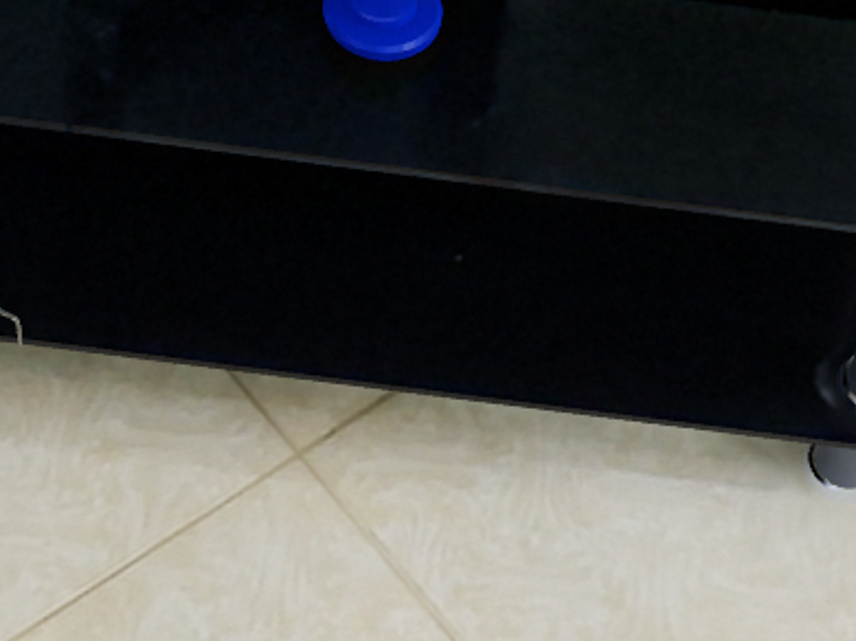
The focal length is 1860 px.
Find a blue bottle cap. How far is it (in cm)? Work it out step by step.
Pixel: (407, 9)
Edges: (325, 16), (440, 16)
Size in pixels = 440 − 325 = 115 px
Actual size ≈ 5.4 cm
Distance from the camera = focal length × actual size / size in pixels = 1860 × 5.4 / 115 = 87.3 cm
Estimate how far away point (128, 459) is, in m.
1.043
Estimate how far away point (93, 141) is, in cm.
106.4
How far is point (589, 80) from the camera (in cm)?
88.6
